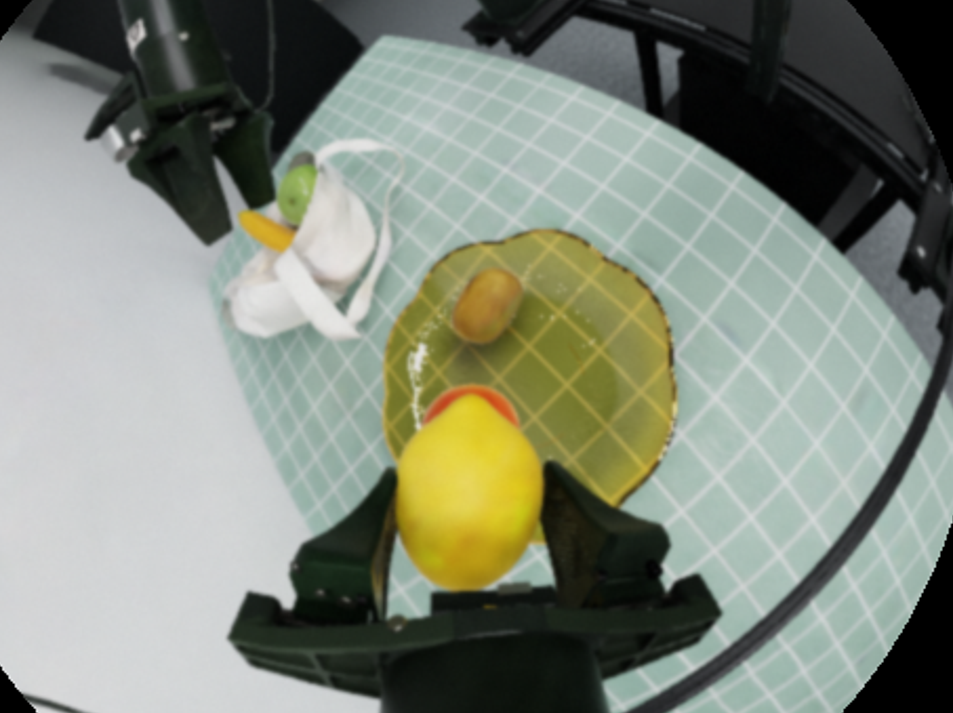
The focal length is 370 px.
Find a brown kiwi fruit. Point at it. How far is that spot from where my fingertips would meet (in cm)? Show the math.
Where the fingertips would meet: pixel (468, 486), depth ≈ 15.8 cm
Brown kiwi fruit: pixel (476, 316), depth ≈ 28.1 cm
Forward = object depth − fingertip depth = 28.1 − 15.8 = 12.3 cm
Right of the fingertips ≈ 1.5 cm
Down from the fingertips ≈ -8.7 cm
Total distance = √(forward² + right² + down²) = √(12.3² + 1.5² + (-8.7)²) = 15.1 cm
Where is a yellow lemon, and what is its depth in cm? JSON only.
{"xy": [484, 459], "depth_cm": 12.7}
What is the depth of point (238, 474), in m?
0.416
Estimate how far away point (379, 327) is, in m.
0.397
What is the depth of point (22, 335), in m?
0.258
